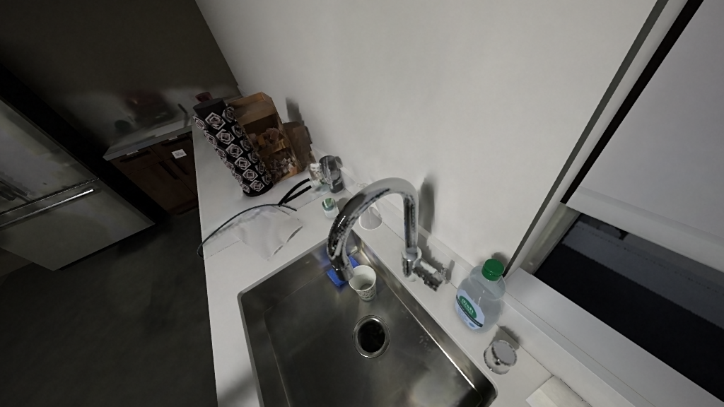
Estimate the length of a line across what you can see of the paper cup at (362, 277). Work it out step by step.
Actual size ≈ 11.3 cm
Opposite edges: (362, 265), (362, 298)
Size in pixels = 298 - 265 = 33 px
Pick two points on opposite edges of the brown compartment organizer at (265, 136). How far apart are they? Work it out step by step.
Actual size ≈ 15.8 cm
Opposite edges: (251, 145), (283, 126)
Size in pixels = sqrt((283 - 251)^2 + (145 - 126)^2) = 37 px
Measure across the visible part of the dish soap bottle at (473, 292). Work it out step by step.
Actual size ≈ 9.0 cm
Opposite edges: (457, 288), (500, 299)
Size in pixels = sqrt((500 - 457)^2 + (299 - 288)^2) = 44 px
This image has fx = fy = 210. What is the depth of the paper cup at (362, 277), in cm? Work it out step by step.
Distance from the camera = focal length * actual size / size in pixels = 210 * 11.3 / 33 = 71.9 cm
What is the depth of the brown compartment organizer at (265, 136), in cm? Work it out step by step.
Distance from the camera = focal length * actual size / size in pixels = 210 * 15.8 / 37 = 89.7 cm
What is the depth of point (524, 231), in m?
0.330
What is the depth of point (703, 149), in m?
0.198
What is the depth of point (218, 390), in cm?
48.2
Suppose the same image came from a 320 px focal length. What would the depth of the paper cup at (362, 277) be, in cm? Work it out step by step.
Distance from the camera = focal length * actual size / size in pixels = 320 * 11.3 / 33 = 109.6 cm
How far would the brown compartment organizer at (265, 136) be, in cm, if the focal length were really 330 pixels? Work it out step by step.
Distance from the camera = focal length * actual size / size in pixels = 330 * 15.8 / 37 = 140.9 cm
